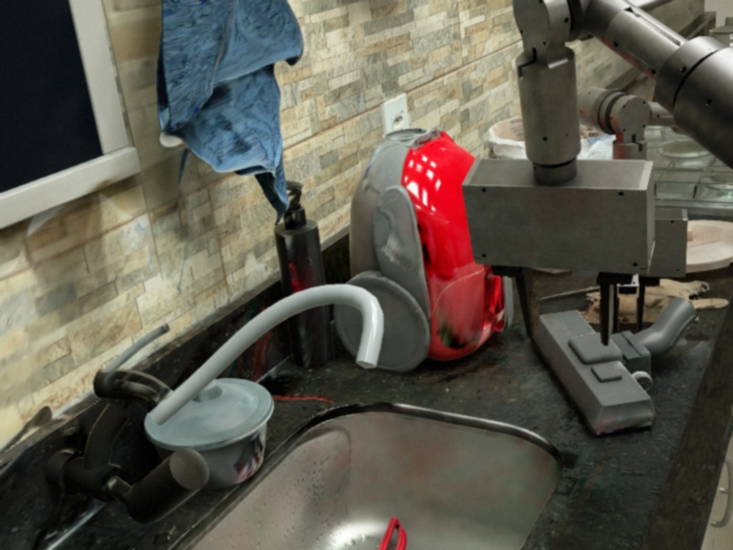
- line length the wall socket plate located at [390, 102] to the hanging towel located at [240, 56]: 55.4 cm.
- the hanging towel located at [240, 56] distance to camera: 96.5 cm.
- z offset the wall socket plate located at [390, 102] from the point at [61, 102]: 61.0 cm.
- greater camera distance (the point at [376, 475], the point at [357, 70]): The point at [357, 70].
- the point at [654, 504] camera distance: 86.5 cm.
